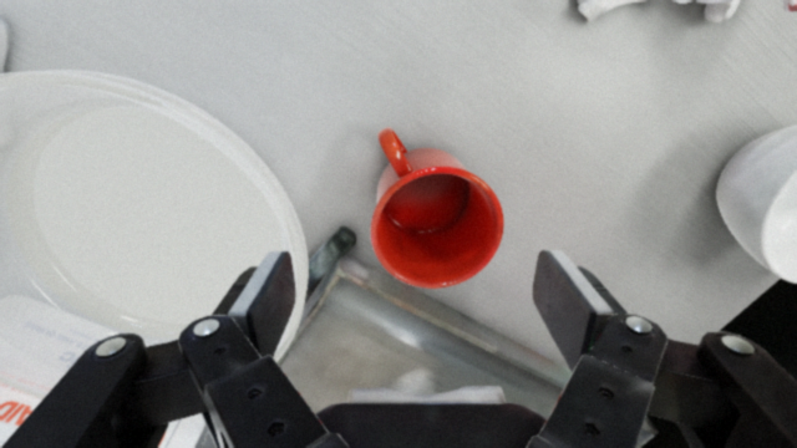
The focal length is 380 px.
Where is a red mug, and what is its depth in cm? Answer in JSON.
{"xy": [455, 207], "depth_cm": 33.7}
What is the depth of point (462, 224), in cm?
32.5
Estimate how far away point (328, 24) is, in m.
0.275
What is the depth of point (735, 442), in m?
0.074
